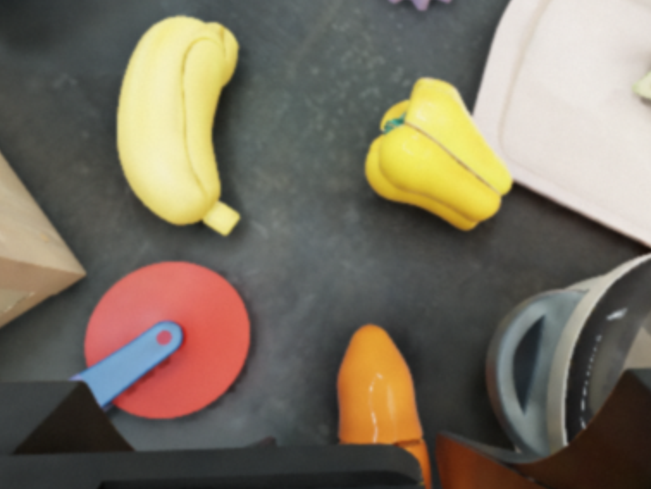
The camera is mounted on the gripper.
- the toy bell pepper at column 409, row 174 camera depth: 14.2 cm
- the toy banana at column 159, row 69 depth from viewpoint: 15.7 cm
- the toy pizza cutter at column 179, row 365 vs the spot at column 434, row 28 farther: the spot at column 434, row 28
- closer one (the spot at column 295, row 90, the spot at column 202, row 364): the spot at column 202, row 364
- estimated depth of the spot at column 362, row 228: 18.1 cm
